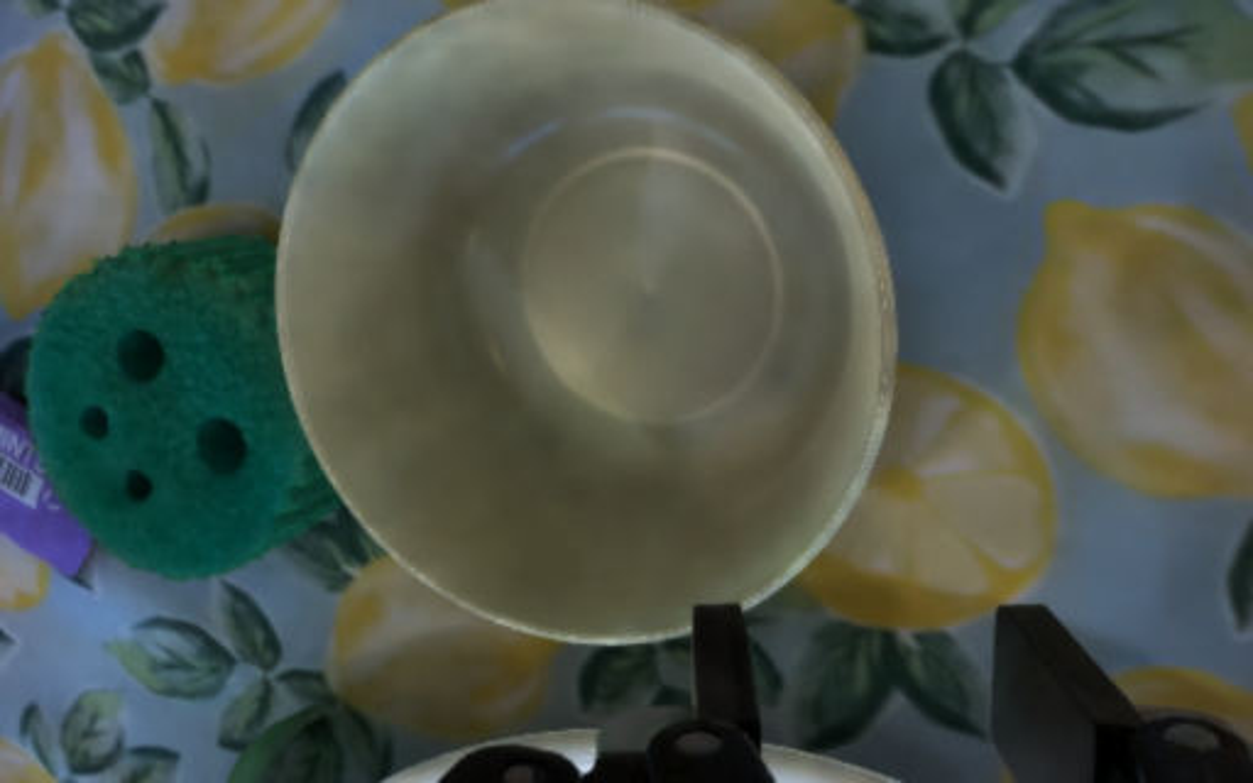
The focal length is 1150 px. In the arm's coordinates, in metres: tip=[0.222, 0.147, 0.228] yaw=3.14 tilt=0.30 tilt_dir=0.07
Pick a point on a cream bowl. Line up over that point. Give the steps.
Cream bowl: at (613, 387)
Going straight down, the gripper lands at: (929, 427)
Error right in the picture ≈ -0.084 m
Error up in the picture ≈ 0.008 m
Picture right, in the arm's axes = (cos(yaw), sin(yaw)) = (cos(3.14), sin(3.14)) = (-1.000, 0.002)
Picture up, in the arm's axes = (-sin(yaw), cos(yaw)) = (-0.002, -1.000)
Move = error right × picture right + error up × picture up = -0.084 × (-1.000, 0.002) + 0.008 × (-0.002, -1.000) = (0.084, -0.008) m
Goal = tip + move = (0.222, 0.147) + (0.084, -0.008) = (0.306, 0.139) m
Length of the move = √(0.084² + (-0.008)²) = 0.084 m
Lined up before moving (within 0.02 m)? 0.084 ≥ 0.02, so no
